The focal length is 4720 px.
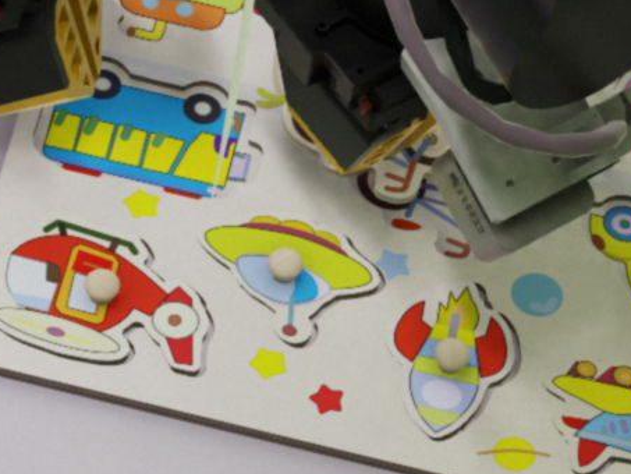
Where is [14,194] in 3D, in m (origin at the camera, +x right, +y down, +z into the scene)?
(-0.109, -0.015, 1.711)

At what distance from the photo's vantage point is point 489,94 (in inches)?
60.75

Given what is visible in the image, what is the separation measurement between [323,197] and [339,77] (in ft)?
0.368

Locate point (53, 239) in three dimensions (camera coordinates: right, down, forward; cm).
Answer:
(-9.4, 0.1, 170.0)

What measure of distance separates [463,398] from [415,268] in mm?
58

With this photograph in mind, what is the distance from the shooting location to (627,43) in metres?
1.542

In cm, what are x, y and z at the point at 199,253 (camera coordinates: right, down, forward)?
(-4.2, 0.6, 170.4)

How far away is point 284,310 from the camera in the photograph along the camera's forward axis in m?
1.692

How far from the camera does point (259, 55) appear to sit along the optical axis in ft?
5.777

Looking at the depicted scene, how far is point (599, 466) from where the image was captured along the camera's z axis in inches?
65.60

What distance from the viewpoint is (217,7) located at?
1.776 meters

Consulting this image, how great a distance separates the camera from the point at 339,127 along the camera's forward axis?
5.464 ft

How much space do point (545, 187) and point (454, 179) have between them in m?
0.031

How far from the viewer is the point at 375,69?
1619 mm

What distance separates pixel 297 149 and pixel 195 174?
0.039m

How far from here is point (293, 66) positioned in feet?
5.364
